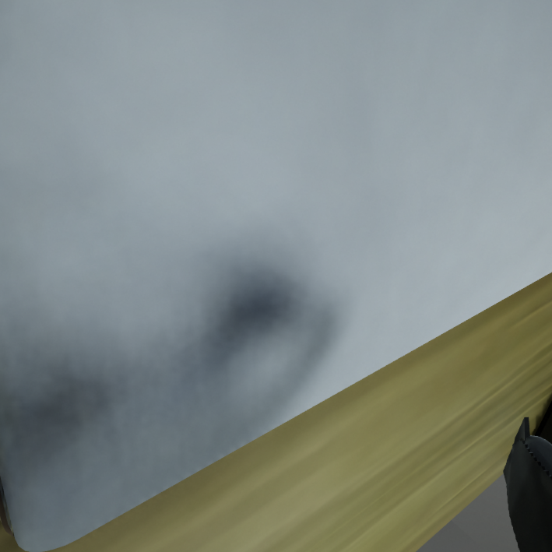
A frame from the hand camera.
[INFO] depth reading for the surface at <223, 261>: 0.10 m
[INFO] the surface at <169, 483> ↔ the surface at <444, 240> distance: 0.09 m
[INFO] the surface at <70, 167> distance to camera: 0.07 m
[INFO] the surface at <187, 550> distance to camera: 0.17 m
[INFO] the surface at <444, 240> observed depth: 0.15 m
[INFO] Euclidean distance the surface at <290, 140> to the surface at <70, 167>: 0.04 m
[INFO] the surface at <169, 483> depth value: 0.13 m
